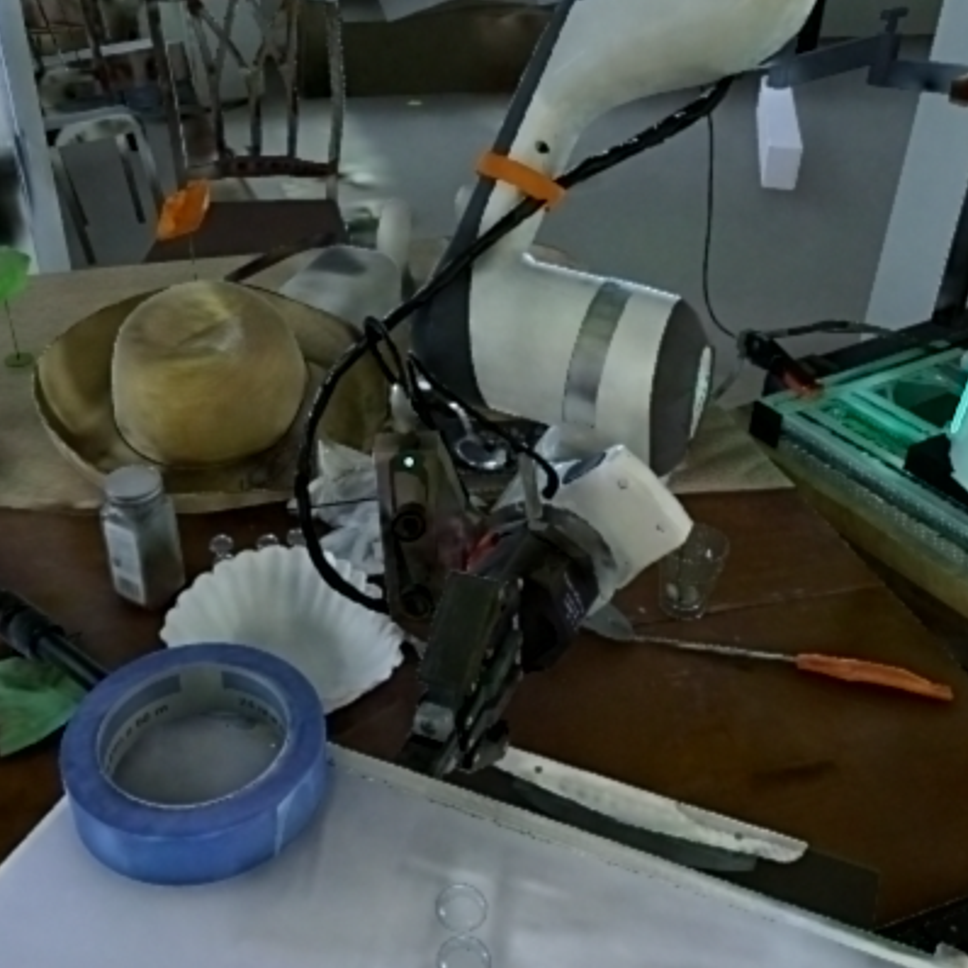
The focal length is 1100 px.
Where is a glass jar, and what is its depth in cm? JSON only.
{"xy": [149, 538], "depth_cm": 82.3}
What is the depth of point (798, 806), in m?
0.701
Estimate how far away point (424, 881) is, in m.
0.418
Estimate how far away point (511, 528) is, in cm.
62.7
